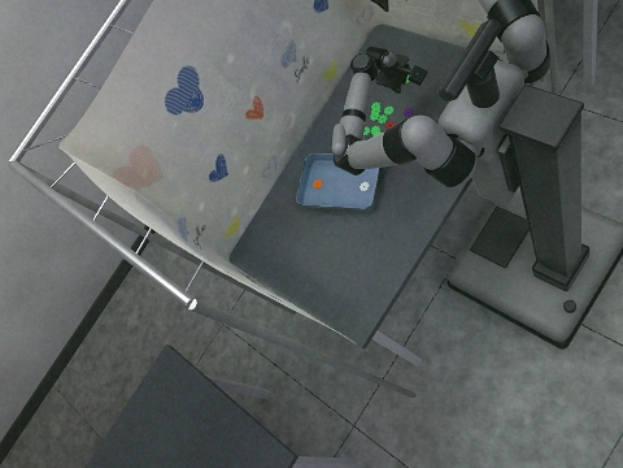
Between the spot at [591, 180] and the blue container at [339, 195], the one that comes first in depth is the blue container at [339, 195].
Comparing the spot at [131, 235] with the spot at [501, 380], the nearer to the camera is the spot at [501, 380].
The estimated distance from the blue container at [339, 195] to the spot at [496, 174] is 0.60m.
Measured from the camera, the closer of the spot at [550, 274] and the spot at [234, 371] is the spot at [550, 274].
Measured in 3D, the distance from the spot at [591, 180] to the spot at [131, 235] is 2.18m.
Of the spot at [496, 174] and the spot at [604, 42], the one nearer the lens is the spot at [496, 174].
